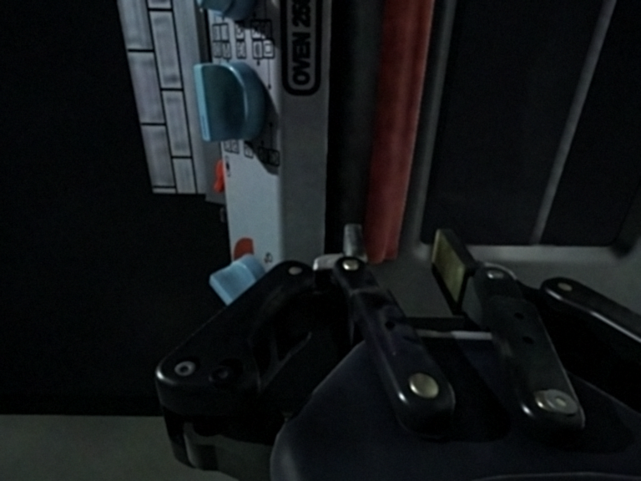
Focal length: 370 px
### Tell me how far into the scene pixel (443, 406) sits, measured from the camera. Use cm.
Approx. 6.8cm

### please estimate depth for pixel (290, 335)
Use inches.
Approx. 4.7in

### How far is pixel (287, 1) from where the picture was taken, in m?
Approx. 0.167m

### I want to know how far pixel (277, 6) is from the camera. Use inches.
Approx. 6.6in

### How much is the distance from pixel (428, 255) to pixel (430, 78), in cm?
Approx. 11.7cm

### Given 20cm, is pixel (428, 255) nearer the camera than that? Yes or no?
No

